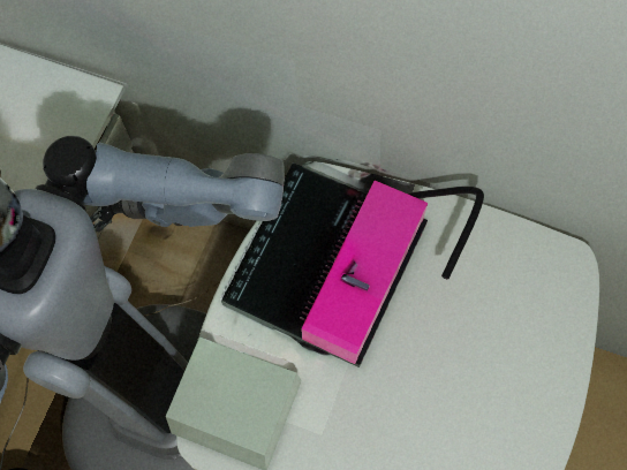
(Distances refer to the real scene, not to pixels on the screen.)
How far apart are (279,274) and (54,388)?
0.543 metres

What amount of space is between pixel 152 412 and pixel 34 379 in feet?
1.313

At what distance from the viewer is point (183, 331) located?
279.9cm

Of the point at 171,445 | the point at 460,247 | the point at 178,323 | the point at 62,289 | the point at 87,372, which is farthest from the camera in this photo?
the point at 178,323

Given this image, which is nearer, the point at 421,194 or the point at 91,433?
the point at 421,194

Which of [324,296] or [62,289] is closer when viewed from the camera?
[62,289]

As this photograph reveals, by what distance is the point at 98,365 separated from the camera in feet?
7.167

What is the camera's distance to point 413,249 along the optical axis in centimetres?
232.8

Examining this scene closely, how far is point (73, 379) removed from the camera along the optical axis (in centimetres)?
211.9

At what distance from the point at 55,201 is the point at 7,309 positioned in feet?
0.700

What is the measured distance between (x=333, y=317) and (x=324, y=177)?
0.361 metres

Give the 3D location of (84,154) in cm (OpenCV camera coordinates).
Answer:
(-41.5, -14.6, 187.5)

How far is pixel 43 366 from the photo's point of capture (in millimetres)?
2107

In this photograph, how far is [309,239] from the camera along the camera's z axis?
7.666 feet

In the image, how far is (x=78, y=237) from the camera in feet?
5.897

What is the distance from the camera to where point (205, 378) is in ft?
7.086

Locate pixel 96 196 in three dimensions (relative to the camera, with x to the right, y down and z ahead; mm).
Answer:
(-397, -71, 1893)

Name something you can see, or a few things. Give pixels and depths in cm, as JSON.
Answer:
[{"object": "pale rectangular box", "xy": [227, 406], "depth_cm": 213.6}]
